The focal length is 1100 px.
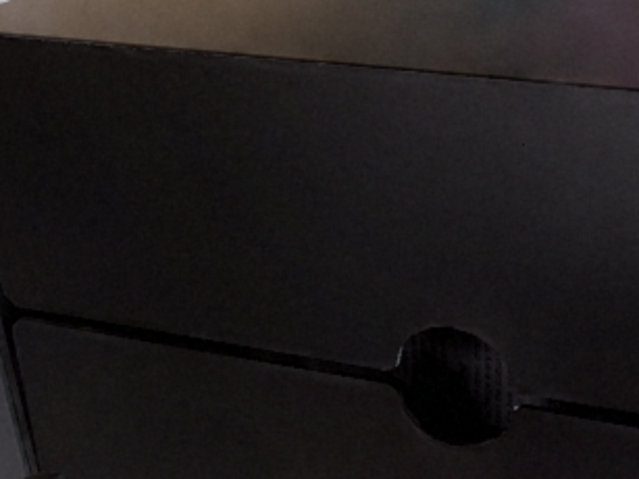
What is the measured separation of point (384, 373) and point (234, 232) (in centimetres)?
6.1

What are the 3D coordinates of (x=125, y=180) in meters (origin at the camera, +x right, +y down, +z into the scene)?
(-0.029, -0.009, 0.177)

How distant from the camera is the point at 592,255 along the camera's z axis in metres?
0.146

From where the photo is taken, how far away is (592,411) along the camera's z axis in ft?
0.589

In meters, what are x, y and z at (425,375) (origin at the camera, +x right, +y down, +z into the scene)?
(0.020, 0.026, 0.211)

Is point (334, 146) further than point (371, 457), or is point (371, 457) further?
point (371, 457)

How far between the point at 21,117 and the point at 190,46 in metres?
0.034

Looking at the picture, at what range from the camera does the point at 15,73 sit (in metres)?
0.178

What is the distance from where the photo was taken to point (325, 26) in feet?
0.562

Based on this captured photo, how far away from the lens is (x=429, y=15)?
0.573 feet

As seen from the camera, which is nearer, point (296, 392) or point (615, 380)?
point (615, 380)

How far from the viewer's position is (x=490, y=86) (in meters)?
0.143

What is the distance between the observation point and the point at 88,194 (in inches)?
7.16

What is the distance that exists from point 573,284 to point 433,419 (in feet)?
0.207

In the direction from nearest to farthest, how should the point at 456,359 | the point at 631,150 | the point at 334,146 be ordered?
the point at 631,150 < the point at 334,146 < the point at 456,359

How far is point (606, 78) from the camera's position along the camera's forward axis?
0.139 metres

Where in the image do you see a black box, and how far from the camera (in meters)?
(583, 190), 0.142 meters
